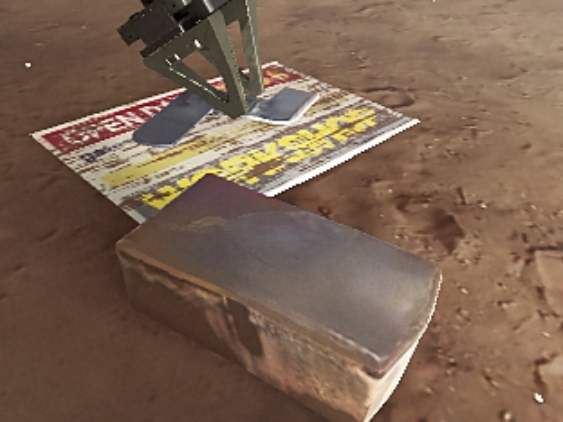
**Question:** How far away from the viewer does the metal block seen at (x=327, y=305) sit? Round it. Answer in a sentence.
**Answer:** Measured from the camera, the metal block seen at (x=327, y=305) is 37 cm away.

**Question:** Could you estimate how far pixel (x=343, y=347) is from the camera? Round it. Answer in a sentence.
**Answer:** The depth at pixel (x=343, y=347) is 34 cm.

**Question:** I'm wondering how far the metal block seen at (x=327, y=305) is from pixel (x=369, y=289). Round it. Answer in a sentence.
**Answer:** The vector from pixel (x=369, y=289) to the metal block seen at (x=327, y=305) has a length of 4 cm.

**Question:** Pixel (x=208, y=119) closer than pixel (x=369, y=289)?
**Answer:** no

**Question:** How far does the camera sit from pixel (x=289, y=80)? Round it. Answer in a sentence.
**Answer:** Measured from the camera, pixel (x=289, y=80) is 89 cm away.

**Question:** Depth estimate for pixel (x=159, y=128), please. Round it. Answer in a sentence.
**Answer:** The range from the camera to pixel (x=159, y=128) is 39 cm.

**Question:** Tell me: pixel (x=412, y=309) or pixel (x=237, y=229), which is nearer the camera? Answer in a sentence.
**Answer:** Of the two, pixel (x=412, y=309) and pixel (x=237, y=229), the one nearest the camera is pixel (x=412, y=309).

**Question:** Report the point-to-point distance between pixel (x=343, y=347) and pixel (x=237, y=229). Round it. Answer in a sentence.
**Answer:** Pixel (x=237, y=229) lies at a distance from pixel (x=343, y=347) of about 14 cm.

